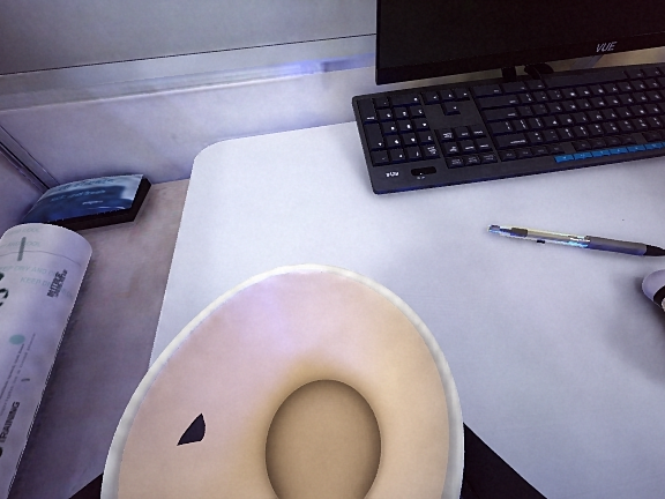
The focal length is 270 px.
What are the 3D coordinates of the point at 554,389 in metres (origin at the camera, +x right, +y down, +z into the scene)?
(0.137, 0.086, 0.162)

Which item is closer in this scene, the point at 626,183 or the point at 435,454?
the point at 435,454

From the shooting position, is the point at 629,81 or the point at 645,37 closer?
the point at 645,37

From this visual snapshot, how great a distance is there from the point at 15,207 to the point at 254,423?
0.444 metres

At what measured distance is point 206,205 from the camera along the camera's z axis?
0.300 meters

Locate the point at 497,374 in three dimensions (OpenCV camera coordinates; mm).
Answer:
(106, 80, 170)

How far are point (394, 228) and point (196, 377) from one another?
21.3 centimetres

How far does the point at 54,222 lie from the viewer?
0.362 metres

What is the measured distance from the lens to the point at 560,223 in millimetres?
247

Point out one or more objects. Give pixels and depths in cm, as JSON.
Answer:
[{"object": "blue packet", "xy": [125, 186], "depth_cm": 38.2}, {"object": "black keyboard", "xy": [439, 117], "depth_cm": 31.9}]

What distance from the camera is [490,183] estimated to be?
0.958 feet

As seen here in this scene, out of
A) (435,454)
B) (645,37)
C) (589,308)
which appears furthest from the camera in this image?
(645,37)

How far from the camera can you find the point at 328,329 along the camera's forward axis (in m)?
0.104

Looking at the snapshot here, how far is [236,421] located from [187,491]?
3.2 cm

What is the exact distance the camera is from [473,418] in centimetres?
15.6

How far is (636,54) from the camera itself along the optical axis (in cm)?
40.9

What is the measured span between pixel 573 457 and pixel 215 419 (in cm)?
18.3

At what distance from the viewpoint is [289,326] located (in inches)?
3.97
